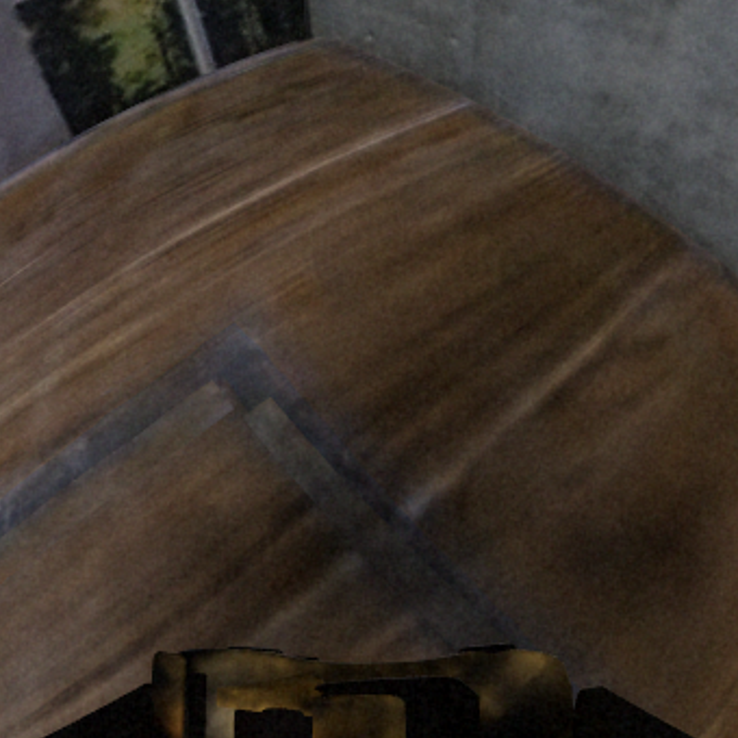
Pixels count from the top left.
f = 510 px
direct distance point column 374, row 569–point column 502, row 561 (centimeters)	4.2
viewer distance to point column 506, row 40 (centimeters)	26.1
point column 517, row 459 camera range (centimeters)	17.6
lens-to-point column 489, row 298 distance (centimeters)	21.5
